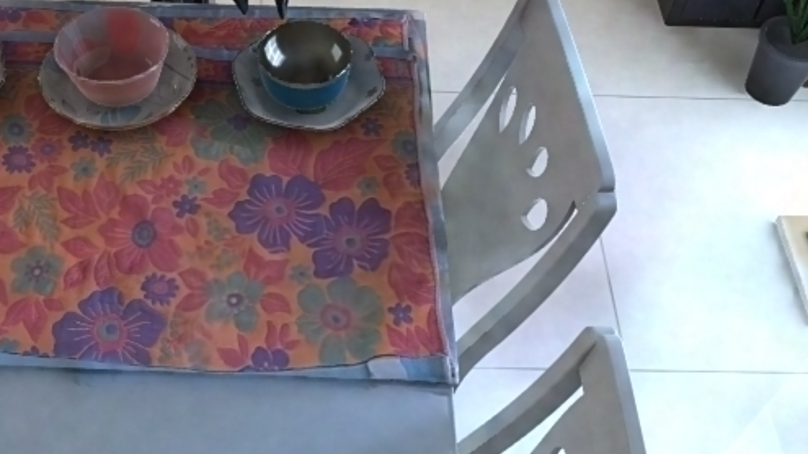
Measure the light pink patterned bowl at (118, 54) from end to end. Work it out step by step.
Real size ~ 14.1 cm
Edges: (57, 35), (160, 71)
Size in pixels = sqrt((160 - 57)**2 + (71 - 35)**2) = 109 px
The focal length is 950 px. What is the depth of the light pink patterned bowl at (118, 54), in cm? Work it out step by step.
Distance from the camera = focal length * real size / size in pixels = 950 * 14.1 / 109 = 122.9 cm
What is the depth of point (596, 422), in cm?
88.0
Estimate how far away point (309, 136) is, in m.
1.232
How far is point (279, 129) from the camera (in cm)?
123.7
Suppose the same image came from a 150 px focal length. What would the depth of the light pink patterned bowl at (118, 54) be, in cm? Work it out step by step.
Distance from the camera = focal length * real size / size in pixels = 150 * 14.1 / 109 = 19.4 cm
